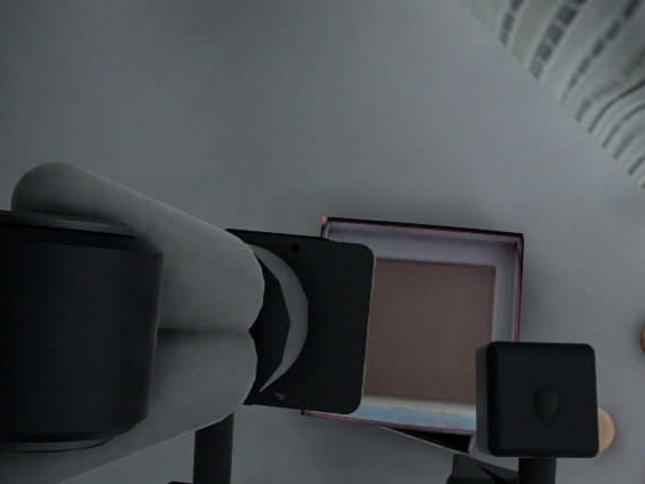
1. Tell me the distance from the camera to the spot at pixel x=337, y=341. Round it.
The spot at pixel x=337, y=341 is at a depth of 30 cm.
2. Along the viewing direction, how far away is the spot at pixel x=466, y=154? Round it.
The depth of the spot at pixel x=466, y=154 is 51 cm.
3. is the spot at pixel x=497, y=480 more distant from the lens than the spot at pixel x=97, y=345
yes
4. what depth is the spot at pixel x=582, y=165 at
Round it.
The estimated depth of the spot at pixel x=582, y=165 from the camera is 50 cm.
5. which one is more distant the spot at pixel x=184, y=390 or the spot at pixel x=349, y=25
Out of the spot at pixel x=184, y=390 and the spot at pixel x=349, y=25, the one further from the camera is the spot at pixel x=349, y=25.
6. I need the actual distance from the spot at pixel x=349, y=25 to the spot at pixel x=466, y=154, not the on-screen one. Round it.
The Euclidean distance from the spot at pixel x=349, y=25 to the spot at pixel x=466, y=154 measures 12 cm.
